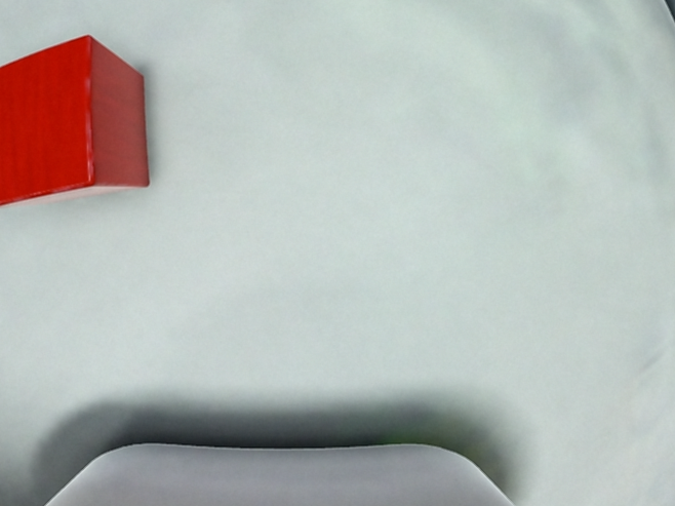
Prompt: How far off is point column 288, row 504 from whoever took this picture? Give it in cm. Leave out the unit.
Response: 7

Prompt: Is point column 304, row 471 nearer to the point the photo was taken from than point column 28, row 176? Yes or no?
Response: no

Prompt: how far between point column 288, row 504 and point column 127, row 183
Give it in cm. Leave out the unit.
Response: 8

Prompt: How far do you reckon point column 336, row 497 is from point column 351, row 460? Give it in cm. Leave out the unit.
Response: 2

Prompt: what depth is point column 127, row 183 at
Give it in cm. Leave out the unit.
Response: 7

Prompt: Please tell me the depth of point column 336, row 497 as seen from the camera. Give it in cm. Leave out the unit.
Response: 8

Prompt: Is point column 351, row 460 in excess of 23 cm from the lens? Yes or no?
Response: no

